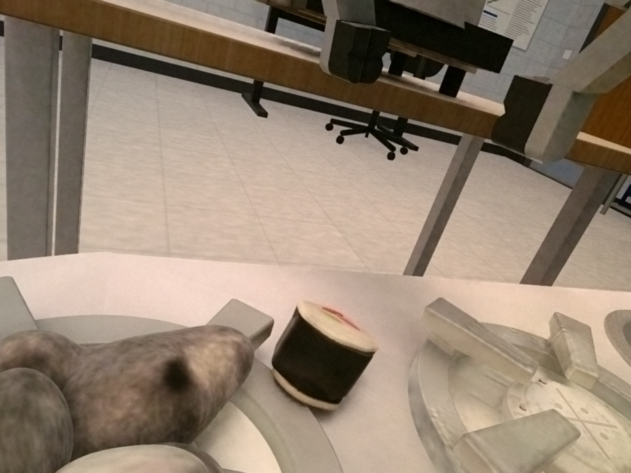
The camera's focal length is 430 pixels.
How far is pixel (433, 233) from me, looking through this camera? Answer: The depth is 34.5 inches.
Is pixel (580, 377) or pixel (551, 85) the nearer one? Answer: Going with pixel (551, 85).
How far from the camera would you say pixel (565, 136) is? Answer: Roughly 4.2 inches.
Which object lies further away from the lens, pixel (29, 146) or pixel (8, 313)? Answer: I think pixel (29, 146).
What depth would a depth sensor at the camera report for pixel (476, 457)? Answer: Its depth is about 4.8 inches.
